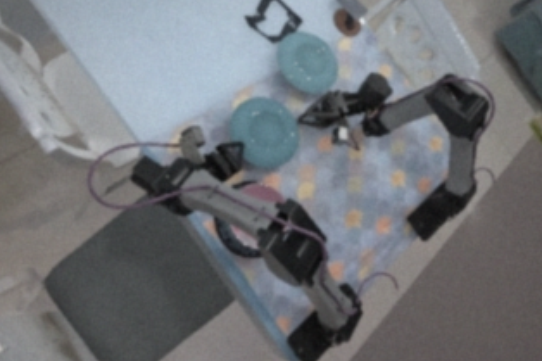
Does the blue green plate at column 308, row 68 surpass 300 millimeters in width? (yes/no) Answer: No.
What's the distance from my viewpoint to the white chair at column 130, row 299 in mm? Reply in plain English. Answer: 1162 millimeters from the camera.
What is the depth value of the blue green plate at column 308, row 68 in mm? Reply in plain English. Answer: 1148 millimeters, roughly.
